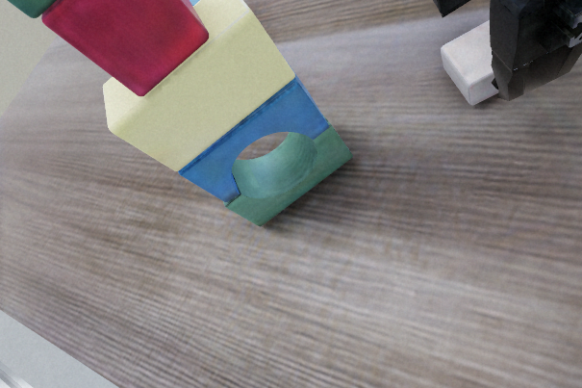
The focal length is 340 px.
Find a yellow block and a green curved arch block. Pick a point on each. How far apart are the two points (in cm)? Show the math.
Yellow block: at (189, 122), depth ≈ 11.9 cm
Green curved arch block: at (291, 172), depth ≈ 17.5 cm
Difference across the image ≈ 3.2 cm
Depth difference = 17.5 - 11.9 = 5.6 cm
Total distance = √(difference across the image² + depth difference²) = √(3.2² + 5.6²) = 6.4 cm
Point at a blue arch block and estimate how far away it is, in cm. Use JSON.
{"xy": [211, 172], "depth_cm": 14.0}
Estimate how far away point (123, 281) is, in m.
0.21
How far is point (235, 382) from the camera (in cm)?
15.3
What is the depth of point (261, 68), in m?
0.12
